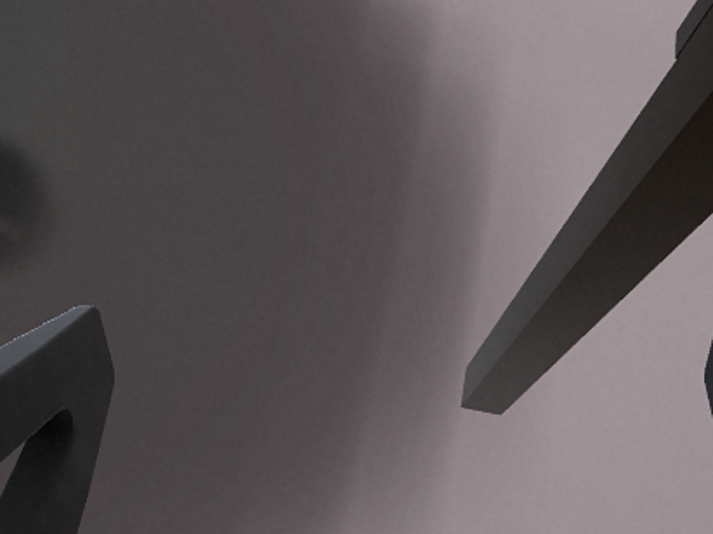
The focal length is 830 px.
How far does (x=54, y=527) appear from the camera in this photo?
0.110 metres

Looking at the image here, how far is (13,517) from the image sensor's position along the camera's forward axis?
108mm

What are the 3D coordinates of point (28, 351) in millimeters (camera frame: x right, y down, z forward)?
(-38, 10, 102)

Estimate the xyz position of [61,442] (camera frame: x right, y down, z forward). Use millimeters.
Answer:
(-38, 23, 113)

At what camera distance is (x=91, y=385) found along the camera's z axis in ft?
0.391

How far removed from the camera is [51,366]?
0.106m

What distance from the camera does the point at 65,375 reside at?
110mm

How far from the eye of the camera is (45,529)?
0.108 m

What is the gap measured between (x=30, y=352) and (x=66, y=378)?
10 mm

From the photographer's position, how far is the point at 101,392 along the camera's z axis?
0.404 feet

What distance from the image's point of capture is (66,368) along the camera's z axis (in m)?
0.111

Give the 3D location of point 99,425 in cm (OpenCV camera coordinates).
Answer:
(-3.6, 2.2, 12.2)

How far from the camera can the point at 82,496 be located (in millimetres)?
117
